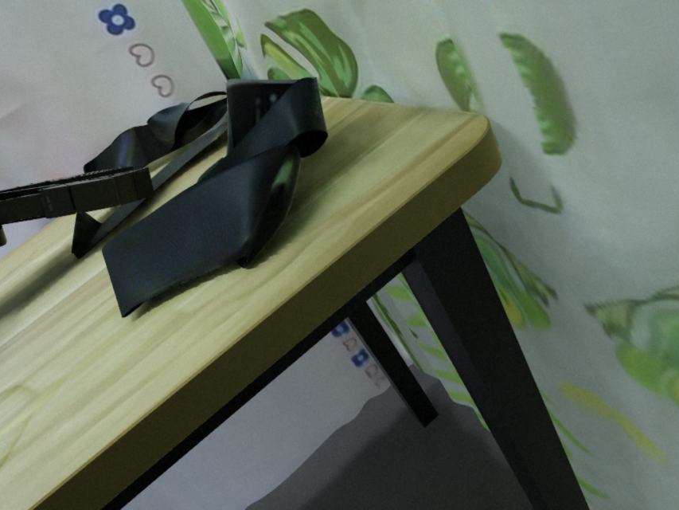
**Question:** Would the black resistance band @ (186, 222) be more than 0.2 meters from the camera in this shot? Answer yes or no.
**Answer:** yes

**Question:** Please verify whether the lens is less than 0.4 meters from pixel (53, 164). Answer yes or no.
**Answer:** no

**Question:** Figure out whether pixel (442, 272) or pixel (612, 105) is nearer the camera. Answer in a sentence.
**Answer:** When pixel (612, 105) and pixel (442, 272) are compared by distance to the camera, the closer is pixel (612, 105).

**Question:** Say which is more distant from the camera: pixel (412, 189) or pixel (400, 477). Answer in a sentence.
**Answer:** Between pixel (412, 189) and pixel (400, 477), the one lying at greater depth is pixel (400, 477).

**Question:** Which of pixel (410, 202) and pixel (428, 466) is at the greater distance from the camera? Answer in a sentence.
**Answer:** Ranking pixel (410, 202) and pixel (428, 466) by depth, the farther comes out as pixel (428, 466).

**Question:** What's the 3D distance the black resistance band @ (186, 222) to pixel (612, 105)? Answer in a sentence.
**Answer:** A string stretched from the black resistance band @ (186, 222) to pixel (612, 105) would measure 0.222 meters.

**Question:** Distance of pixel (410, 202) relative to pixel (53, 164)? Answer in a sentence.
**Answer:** Pixel (53, 164) and pixel (410, 202) are 0.536 meters apart.

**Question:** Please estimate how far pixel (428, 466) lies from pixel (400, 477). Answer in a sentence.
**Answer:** From pixel (428, 466) to pixel (400, 477) it is 0.059 meters.

